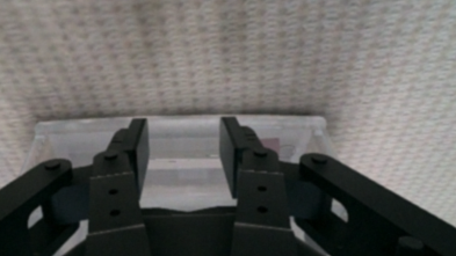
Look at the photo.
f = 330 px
Question: For this frame, decide whether the end effector is aligned with the surface at (219, 100) to within 1 cm. Return JSON.
Answer: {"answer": false}

Question: Determine the vertical component, in the gripper camera image, of the surface at (438, 59)'s offset from the gripper's pointing line. Measure in cm. Return JSON. Positive means up.
Answer: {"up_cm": 2.6}

Question: How far should the end effector advance along its axis to be level with the surface at (438, 59)? Measure in cm. Return JSON.
Answer: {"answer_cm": 6.7}

Question: How much approach distance remains between the fingertips and the surface at (219, 100)? Measure in cm. Return JSON.
Answer: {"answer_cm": 8.0}

Question: Does the surface at (438, 59) sit on the left-hand side of the gripper in this picture? Return JSON.
Answer: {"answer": false}

